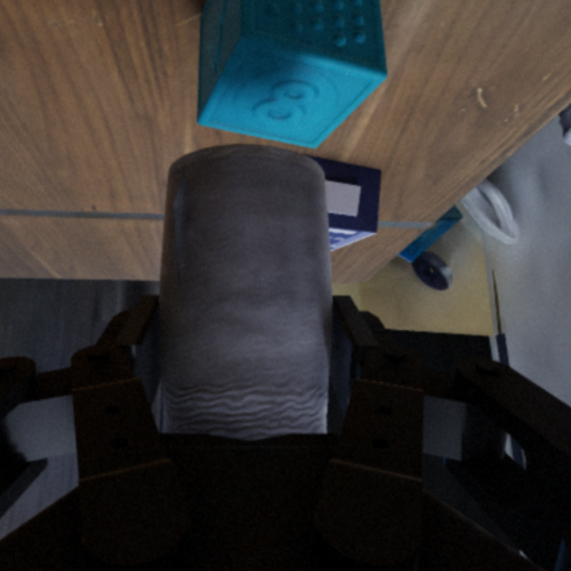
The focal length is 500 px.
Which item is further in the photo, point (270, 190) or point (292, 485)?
point (270, 190)

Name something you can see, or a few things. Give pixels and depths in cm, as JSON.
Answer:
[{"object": "teal block", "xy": [258, 64], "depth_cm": 16.6}]

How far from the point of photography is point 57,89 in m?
0.256

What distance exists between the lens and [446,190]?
40.1cm

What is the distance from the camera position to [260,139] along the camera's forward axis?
314mm

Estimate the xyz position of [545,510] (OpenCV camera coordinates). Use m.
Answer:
(0.044, 0.038, 0.091)

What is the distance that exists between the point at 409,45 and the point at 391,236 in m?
0.272

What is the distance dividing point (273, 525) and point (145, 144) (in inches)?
11.35

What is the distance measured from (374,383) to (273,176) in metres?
0.064

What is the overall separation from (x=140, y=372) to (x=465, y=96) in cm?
24.4

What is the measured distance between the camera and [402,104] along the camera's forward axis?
0.935ft

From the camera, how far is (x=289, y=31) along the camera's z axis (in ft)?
0.531

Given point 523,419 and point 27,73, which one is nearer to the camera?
point 523,419

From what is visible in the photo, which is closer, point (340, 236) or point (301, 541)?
point (301, 541)

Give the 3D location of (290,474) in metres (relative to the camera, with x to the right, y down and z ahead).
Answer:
(0.000, 0.029, 0.079)

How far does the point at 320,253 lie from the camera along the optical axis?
14.0 centimetres

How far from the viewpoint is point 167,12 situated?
8.25 inches

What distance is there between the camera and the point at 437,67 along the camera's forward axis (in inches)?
10.04
